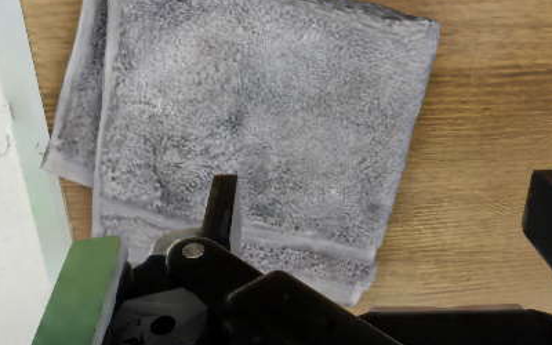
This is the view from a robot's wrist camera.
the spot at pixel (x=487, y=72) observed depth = 309 mm
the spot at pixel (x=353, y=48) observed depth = 272 mm
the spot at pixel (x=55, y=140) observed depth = 305 mm
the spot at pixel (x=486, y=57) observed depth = 305 mm
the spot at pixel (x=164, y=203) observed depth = 305 mm
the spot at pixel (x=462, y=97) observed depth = 314 mm
